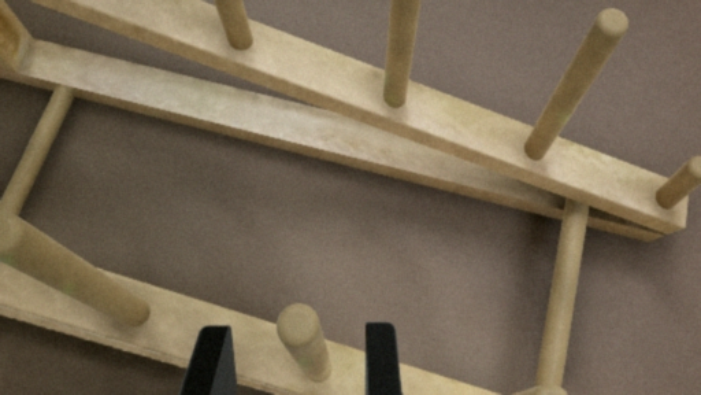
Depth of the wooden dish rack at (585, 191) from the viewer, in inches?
Roughly 9.4 inches.
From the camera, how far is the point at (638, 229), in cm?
It's roughly 25.8 centimetres from the lens.
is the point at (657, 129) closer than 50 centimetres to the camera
yes
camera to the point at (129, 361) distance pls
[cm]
Approximately 25.0 centimetres.
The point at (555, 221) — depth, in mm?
Roughly 270 millimetres.
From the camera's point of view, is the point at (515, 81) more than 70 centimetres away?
no
